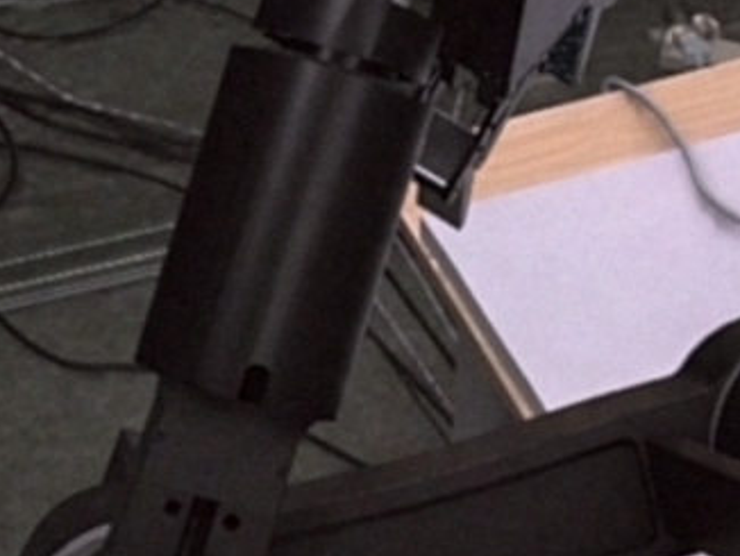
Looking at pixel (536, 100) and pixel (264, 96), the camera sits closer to pixel (264, 96).
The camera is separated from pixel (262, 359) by 0.64 m.
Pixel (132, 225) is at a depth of 2.49 m.
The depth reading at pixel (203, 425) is 0.66 m.
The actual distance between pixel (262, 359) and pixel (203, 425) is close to 0.03 m.
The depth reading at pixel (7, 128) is 2.63 m.
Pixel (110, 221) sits 2.49 m from the camera.
